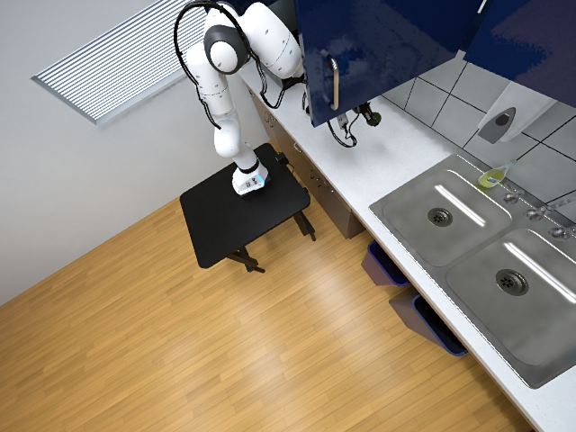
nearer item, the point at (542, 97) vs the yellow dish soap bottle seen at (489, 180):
The point at (542, 97).
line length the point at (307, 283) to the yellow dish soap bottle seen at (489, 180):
141.0cm.
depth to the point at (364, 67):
42.5cm.
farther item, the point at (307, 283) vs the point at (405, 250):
The point at (307, 283).
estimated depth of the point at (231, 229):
111.4cm.
